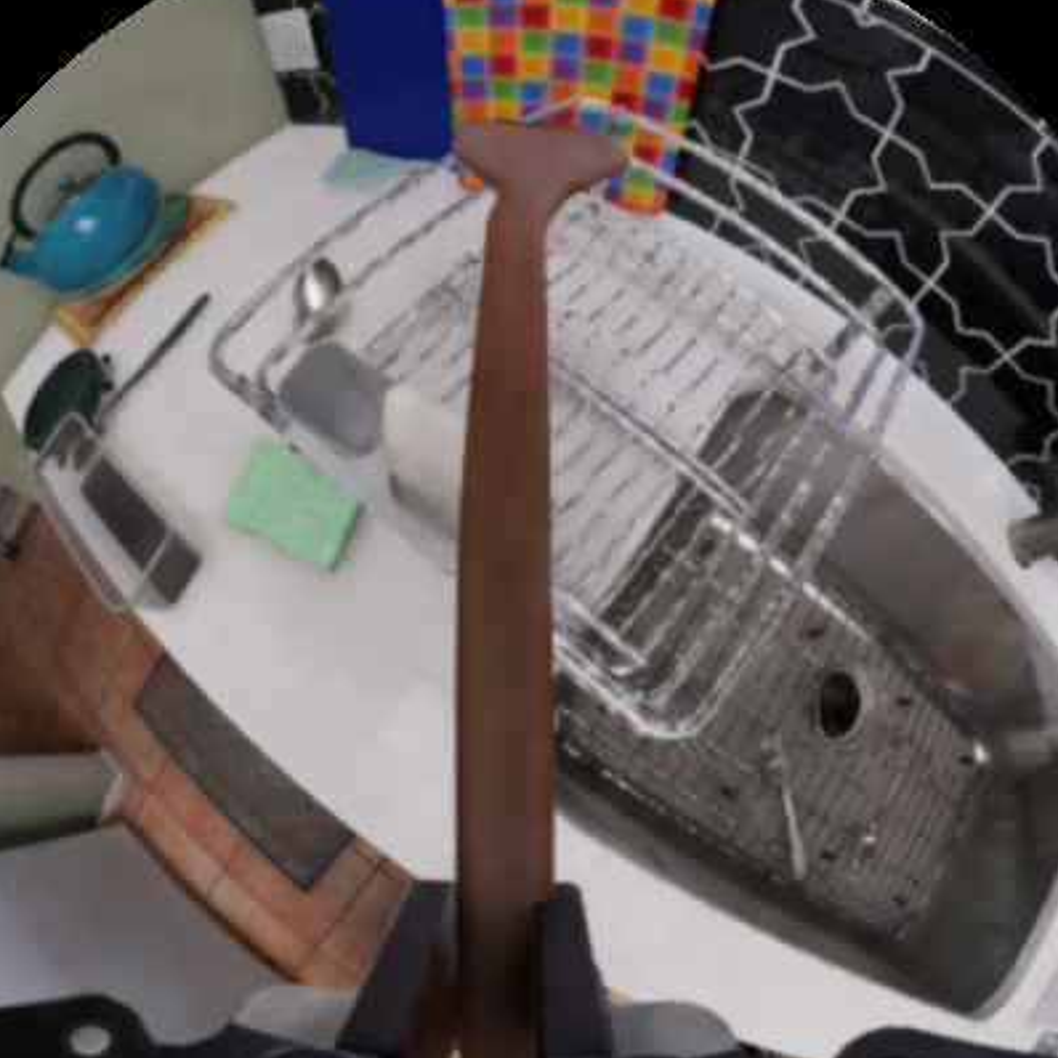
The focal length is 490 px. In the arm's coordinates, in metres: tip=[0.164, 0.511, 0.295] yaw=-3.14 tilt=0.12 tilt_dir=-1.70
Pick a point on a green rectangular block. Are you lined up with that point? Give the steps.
Green rectangular block: at (301, 503)
Where the gripper would land: (514, 765)
Gap right in the picture ≈ -0.150 m
Gap up in the picture ≈ 0.169 m
Picture right, in the arm's axes = (cos(yaw), sin(yaw)) = (cos(-3.14), sin(-3.14)) = (-1.000, -0.002)
Picture up, in the arm's axes = (-sin(yaw), cos(yaw)) = (0.002, -1.000)
Move = gap right · picture right + gap up · picture up = -0.150 · (-1.000, -0.002) + 0.169 · (0.002, -1.000) = (0.150, -0.169) m
Target = tip + move = (0.164, 0.511) + (0.150, -0.169) = (0.314, 0.342) m
Length of the move = √(0.150² + (-0.169)²) = 0.226 m
Lined up (within 0.02 m)? 0.226 ≥ 0.02, so no
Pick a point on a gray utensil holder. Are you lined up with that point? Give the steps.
Gray utensil holder: at (322, 386)
Where the gripper would land: (514, 765)
Gap right in the picture ≈ -0.108 m
Gap up in the picture ≈ 0.204 m
Picture right, in the arm's axes = (cos(yaw), sin(yaw)) = (cos(-3.14), sin(-3.14)) = (-1.000, -0.002)
Picture up, in the arm's axes = (-sin(yaw), cos(yaw)) = (0.002, -1.000)
Move = gap right · picture right + gap up · picture up = -0.108 · (-1.000, -0.002) + 0.204 · (0.002, -1.000) = (0.108, -0.204) m
Target = tip + move = (0.164, 0.511) + (0.108, -0.204) = (0.272, 0.307) m
Length of the move = √(0.108² + (-0.204)²) = 0.231 m
Lined up (within 0.02 m)? 0.231 ≥ 0.02, so no
